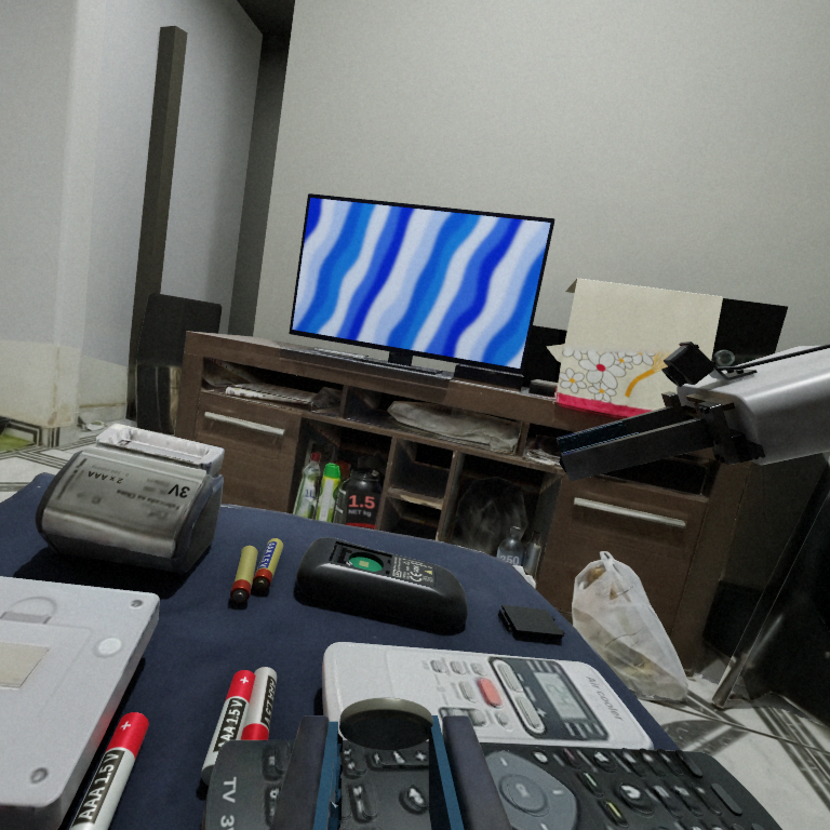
Along the approach axis only, how far from the fingertips to the black glucose meter?
=> 0.164 m
